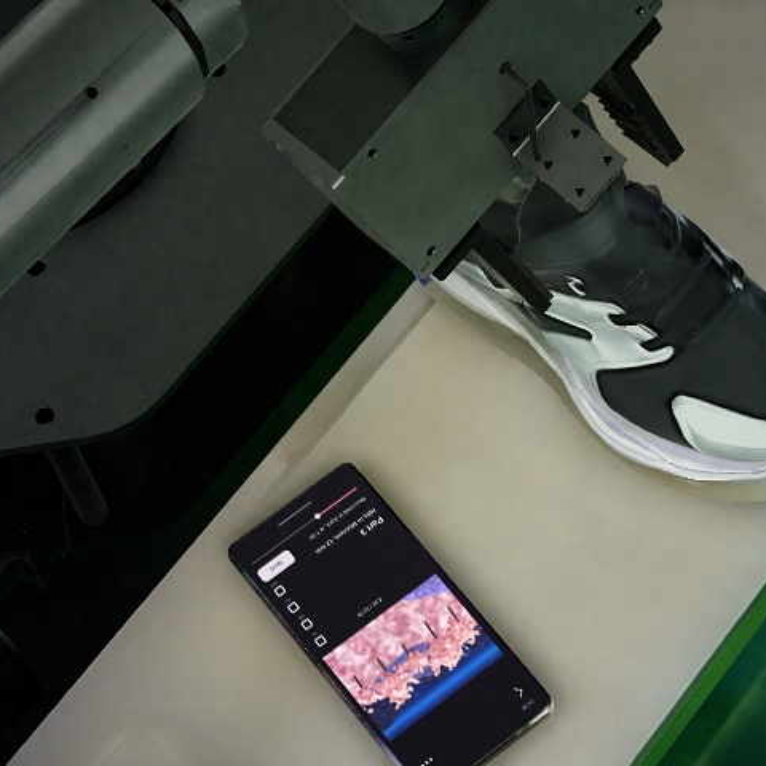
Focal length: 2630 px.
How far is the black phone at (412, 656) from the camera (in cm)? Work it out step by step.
True size: about 16.1 cm
Endpoints: (288, 502), (494, 758)
Size in the image = sqrt((494 - 288)^2 + (758 - 502)^2) = 329 px
Depth = focal length * true size / size in the image = 2630 * 16.1 / 329 = 128.7 cm
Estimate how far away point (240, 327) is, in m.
1.878
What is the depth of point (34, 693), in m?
1.845
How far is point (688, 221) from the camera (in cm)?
120.9
